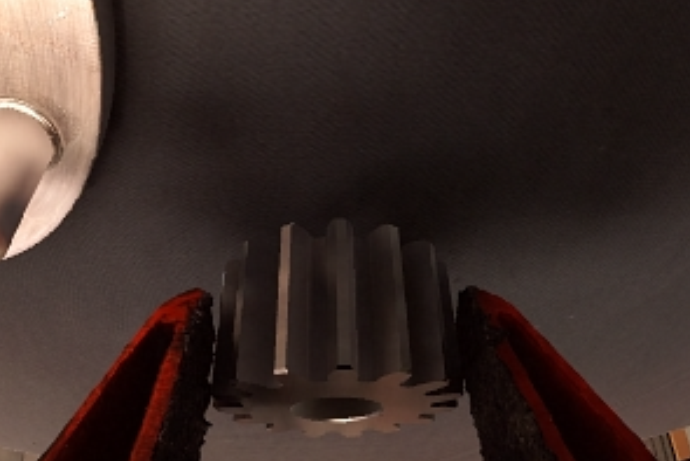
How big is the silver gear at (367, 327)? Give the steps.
True span ≈ 4.0 cm
Edge pixels: (217, 327), (455, 327)
Apparent span = 455 − 217 = 238 px
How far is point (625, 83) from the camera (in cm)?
9.1
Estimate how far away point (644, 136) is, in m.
0.099
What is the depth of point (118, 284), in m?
0.131
